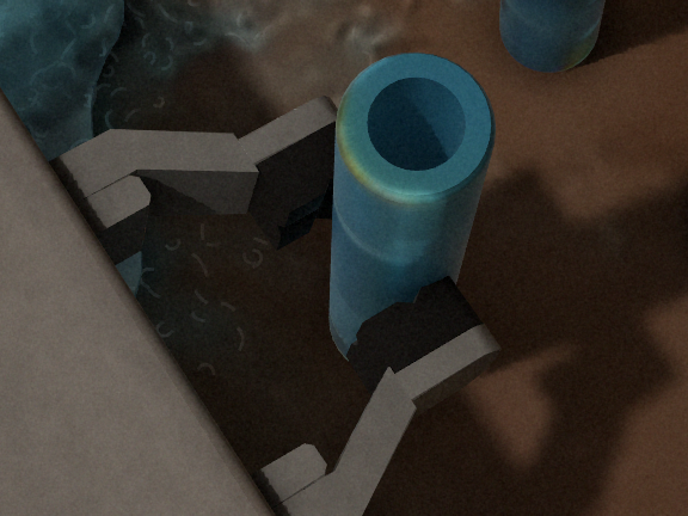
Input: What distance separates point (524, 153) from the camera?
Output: 42.8 cm
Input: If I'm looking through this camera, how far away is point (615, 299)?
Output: 42.1 cm
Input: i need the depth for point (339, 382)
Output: 42.1 cm
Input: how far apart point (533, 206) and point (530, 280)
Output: 1.5 cm
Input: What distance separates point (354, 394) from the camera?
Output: 42.0 cm
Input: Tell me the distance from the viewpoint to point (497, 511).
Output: 41.4 cm
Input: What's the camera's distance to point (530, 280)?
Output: 42.3 cm
